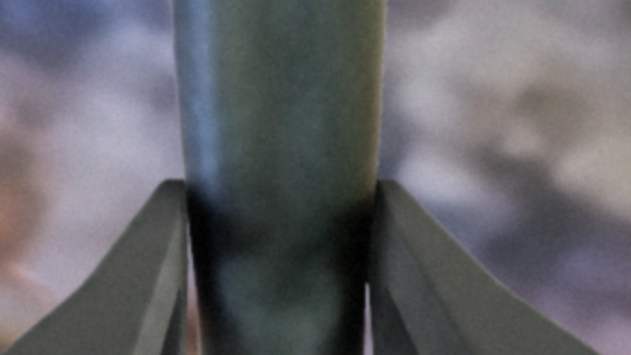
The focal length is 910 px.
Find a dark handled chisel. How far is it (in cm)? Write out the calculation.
Location: (266, 296)
Edge pixels: (183, 174), (376, 174)
Apparent span = 376 - 183 = 193 px
Real span ≈ 2.5 cm
Depth = focal length × real span / apparent span = 910 × 2.5 / 193 = 11.8 cm
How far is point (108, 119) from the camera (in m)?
0.149
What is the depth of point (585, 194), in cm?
15.3
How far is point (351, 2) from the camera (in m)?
0.105
